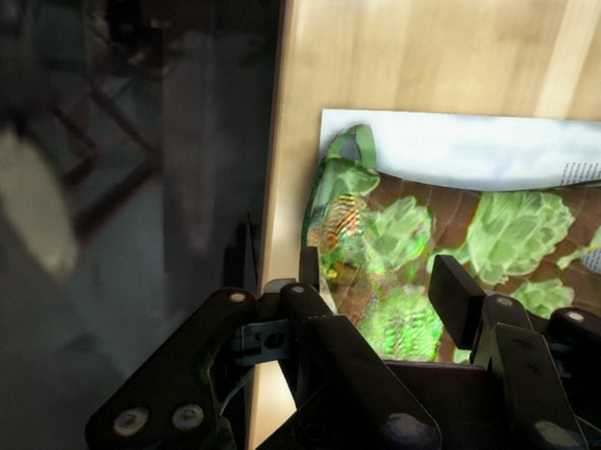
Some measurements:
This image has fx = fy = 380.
How far off is the spot at <541, 268> from whoever took this picture?
(1) 0.526 metres
(2) 0.285 metres
-> 2
Could you work out the distance between the spot at <570, 412> and the spot at <550, 417>?
-> 0.005 metres
Tell me the distance from the viewpoint to the spot at <550, 417>.
(1) 0.192 metres
(2) 0.070 metres
(3) 0.116 metres
(4) 0.319 metres
-> 2
Can you tell how far the spot at <255, 308> is from the camera?
(1) 0.113 metres
(2) 0.595 metres
(3) 0.342 metres
(4) 0.197 metres
-> 1
Give me the depth of the spot at <570, 412>.
(1) 0.318 metres
(2) 0.072 metres
(3) 0.151 metres
(4) 0.034 metres
-> 2
